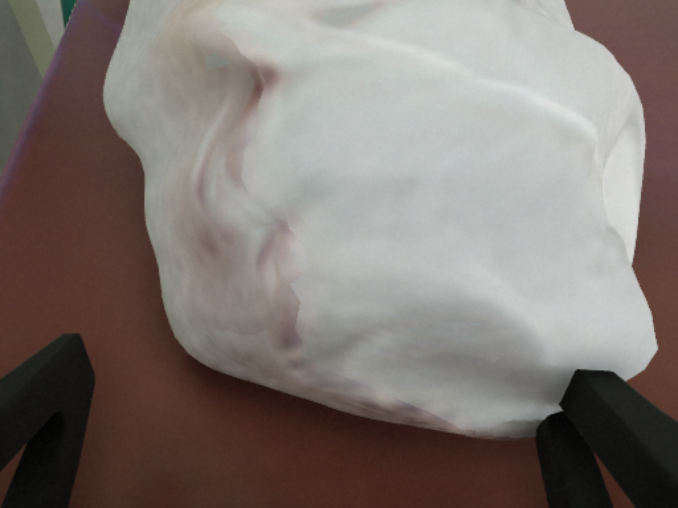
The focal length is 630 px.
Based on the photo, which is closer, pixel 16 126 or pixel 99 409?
pixel 99 409

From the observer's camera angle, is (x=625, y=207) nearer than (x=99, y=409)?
Yes

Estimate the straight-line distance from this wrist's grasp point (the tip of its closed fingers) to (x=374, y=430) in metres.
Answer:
0.04

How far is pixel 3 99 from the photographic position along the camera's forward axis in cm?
46.1

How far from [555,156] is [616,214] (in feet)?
0.16

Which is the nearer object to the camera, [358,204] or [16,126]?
[358,204]

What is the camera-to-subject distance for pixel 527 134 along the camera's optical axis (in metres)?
0.10

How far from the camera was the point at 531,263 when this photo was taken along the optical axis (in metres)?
0.10

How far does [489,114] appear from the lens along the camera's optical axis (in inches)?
3.81

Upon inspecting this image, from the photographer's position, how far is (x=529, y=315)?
0.10 meters

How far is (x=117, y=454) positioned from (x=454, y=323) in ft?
0.32

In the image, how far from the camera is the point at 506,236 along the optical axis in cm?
10.1

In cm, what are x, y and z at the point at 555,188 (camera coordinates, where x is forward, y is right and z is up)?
(9.9, 3.4, 1.0)

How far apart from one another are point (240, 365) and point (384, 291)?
0.185 ft

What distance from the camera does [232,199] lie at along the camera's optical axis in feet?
0.37

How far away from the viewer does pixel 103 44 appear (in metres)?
0.26

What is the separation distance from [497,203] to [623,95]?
0.04 metres

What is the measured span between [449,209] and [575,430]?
0.158 feet

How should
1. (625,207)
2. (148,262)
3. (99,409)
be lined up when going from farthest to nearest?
(148,262) > (99,409) > (625,207)

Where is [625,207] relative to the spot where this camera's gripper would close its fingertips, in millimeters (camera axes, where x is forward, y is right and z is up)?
(13, 69, 29)

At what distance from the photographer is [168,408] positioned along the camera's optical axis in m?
0.16

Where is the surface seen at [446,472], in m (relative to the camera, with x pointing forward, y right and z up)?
(0.150, 0.026, -0.052)

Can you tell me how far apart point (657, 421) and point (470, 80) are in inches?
2.21

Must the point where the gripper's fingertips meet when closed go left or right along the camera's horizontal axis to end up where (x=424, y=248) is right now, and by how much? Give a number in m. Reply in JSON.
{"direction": "right", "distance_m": 0.019}

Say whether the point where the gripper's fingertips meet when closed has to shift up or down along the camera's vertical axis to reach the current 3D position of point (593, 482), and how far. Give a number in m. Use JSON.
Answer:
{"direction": "down", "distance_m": 0.020}

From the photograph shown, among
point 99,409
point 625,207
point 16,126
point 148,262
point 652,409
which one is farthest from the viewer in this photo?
point 16,126

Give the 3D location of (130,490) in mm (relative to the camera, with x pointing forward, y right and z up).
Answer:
(148, -49, -55)
